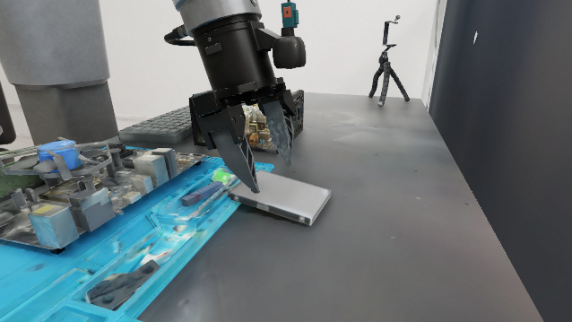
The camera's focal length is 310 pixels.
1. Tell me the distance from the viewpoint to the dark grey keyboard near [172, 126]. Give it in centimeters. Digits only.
58.3
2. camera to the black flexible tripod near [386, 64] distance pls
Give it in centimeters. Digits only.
85.9
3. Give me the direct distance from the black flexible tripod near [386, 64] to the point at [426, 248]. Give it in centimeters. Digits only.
69.9
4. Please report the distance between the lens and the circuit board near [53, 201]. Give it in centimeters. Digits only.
34.5
